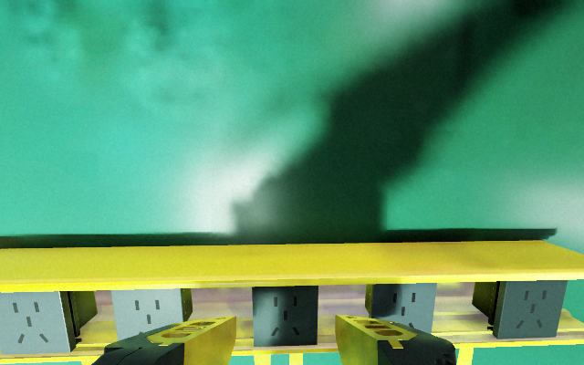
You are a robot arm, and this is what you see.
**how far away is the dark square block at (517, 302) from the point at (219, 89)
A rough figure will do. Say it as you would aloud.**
Twenty-six centimetres.

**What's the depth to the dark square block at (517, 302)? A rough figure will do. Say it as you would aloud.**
Thirteen centimetres.

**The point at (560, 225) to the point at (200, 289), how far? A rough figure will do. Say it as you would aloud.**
Thirty-three centimetres.

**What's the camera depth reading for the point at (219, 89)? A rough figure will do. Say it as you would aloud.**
Fifteen centimetres.

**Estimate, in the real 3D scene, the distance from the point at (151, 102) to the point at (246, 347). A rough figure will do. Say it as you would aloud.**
Nineteen centimetres.

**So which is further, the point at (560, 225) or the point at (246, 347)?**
The point at (560, 225).

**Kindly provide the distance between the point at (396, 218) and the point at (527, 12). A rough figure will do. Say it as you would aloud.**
Nineteen centimetres.

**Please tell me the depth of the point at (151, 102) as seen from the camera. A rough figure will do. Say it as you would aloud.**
Fifteen centimetres.

